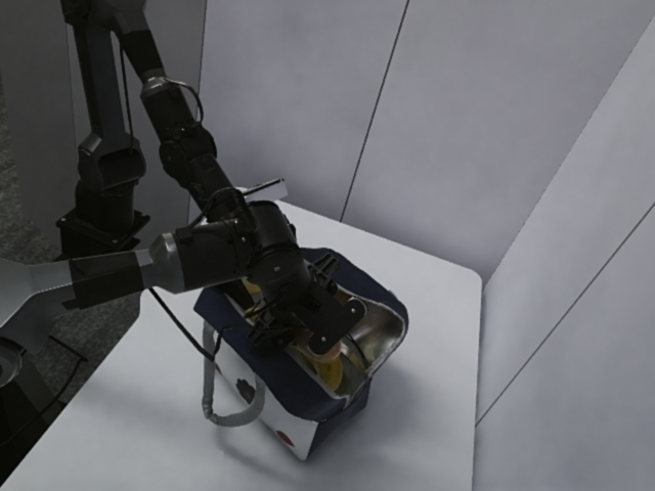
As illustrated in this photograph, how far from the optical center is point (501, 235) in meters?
1.109

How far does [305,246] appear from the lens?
1093 millimetres

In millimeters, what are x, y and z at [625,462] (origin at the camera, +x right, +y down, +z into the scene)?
(261, 190, 460)

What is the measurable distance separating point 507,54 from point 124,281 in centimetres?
78.3

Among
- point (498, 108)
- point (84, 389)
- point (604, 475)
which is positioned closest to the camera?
point (604, 475)

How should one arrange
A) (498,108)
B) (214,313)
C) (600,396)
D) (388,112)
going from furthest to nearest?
(388,112) → (498,108) → (214,313) → (600,396)

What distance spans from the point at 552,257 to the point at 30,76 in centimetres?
146.8

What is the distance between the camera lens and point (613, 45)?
0.857m

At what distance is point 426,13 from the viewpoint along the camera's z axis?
94.7 cm

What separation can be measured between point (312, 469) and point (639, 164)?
58.5 centimetres

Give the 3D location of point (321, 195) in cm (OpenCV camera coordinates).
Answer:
(-1.3, -11.8, 123.9)

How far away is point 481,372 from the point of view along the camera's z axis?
3.118ft

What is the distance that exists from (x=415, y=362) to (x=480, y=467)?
8.01 inches

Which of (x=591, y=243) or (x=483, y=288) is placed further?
(x=483, y=288)

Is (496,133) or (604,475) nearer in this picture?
(604,475)

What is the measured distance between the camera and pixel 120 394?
741mm

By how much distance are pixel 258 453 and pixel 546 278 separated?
506 mm

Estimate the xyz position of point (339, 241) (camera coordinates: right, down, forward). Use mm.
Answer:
(26, -8, 1131)

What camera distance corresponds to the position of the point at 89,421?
70.1 cm

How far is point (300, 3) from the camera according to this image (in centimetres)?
101.6

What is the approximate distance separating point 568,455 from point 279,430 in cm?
36.8

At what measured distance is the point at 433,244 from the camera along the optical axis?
118.8 centimetres

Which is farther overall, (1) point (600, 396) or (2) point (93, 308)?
(2) point (93, 308)
